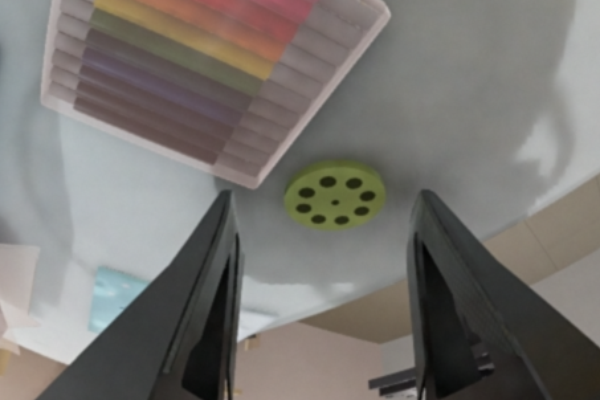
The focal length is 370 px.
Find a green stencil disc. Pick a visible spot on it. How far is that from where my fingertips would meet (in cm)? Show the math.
Where the fingertips would meet: pixel (325, 207), depth ~ 10.5 cm
Green stencil disc: pixel (351, 200), depth ~ 10.8 cm
Forward = object depth - fingertip depth = 10.8 - 10.5 = 0.3 cm
Right of the fingertips ~ 0.8 cm
Down from the fingertips ~ -0.2 cm
Distance = sqrt(forward**2 + right**2 + down**2) = sqrt(0.3**2 + 0.8**2 + (-0.2)**2) = 0.9 cm
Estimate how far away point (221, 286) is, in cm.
9.4
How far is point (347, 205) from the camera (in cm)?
11.0
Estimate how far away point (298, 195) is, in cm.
10.6
